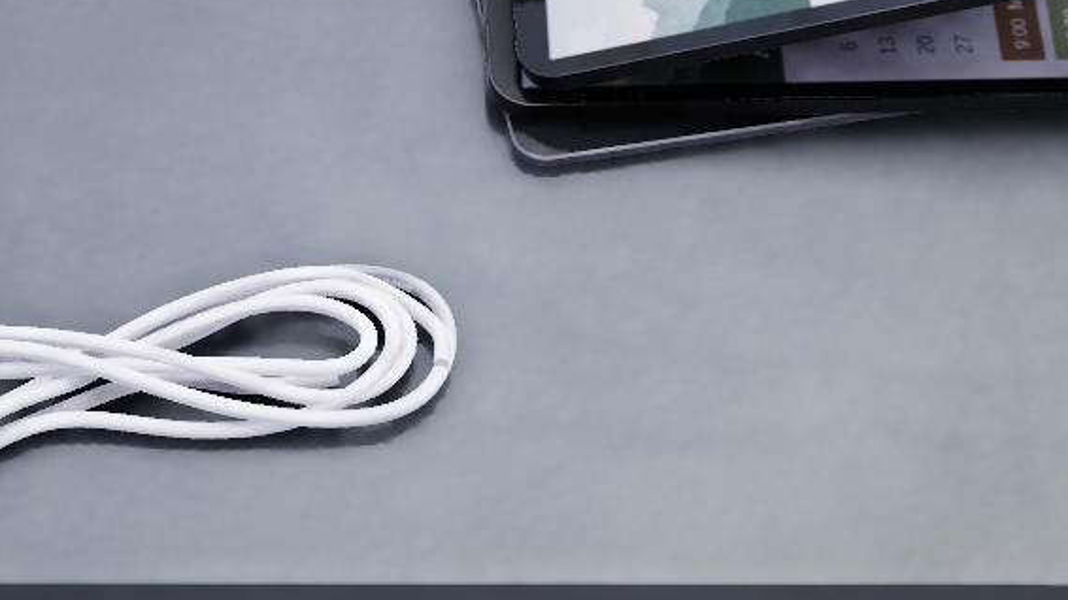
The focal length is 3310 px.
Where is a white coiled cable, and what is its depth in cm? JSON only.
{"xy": [25, 351], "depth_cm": 83.0}
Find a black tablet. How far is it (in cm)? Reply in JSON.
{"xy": [617, 138], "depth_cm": 89.0}
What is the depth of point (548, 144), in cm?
88.8
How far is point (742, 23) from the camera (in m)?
0.874
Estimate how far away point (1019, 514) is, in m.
0.839
